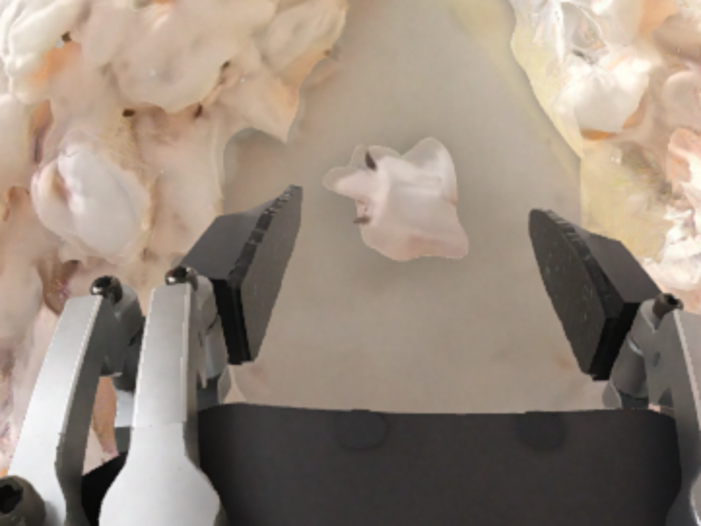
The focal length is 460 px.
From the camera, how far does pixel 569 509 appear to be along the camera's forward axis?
0.037m

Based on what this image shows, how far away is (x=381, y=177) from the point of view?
7.04 inches

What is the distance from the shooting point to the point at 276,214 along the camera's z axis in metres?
0.102

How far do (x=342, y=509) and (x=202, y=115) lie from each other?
21.3 centimetres

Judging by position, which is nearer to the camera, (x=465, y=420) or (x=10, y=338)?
(x=465, y=420)

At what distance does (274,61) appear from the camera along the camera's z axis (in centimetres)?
21.2

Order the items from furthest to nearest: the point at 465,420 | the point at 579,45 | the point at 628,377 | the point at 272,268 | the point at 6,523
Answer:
the point at 579,45 > the point at 272,268 > the point at 628,377 > the point at 465,420 > the point at 6,523

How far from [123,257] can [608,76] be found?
233mm

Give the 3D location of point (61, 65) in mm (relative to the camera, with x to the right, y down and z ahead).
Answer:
(-129, -87, 163)

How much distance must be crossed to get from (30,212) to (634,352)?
23.3 centimetres

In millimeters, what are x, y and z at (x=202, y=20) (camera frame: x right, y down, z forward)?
(-62, -99, 165)

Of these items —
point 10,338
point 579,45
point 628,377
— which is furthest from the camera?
point 579,45

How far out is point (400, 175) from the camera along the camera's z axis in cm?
18.4

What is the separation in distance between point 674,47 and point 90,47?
0.892 ft

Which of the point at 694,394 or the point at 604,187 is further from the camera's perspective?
the point at 604,187

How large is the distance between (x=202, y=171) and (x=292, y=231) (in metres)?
0.103

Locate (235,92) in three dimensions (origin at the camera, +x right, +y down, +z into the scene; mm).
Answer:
(-55, -81, 204)

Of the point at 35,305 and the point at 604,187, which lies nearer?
the point at 35,305

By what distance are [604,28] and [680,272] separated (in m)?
0.127

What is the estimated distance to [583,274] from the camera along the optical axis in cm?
8.7

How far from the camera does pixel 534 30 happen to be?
0.695 ft

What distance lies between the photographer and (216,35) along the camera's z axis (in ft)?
0.560

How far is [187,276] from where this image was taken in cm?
7.0
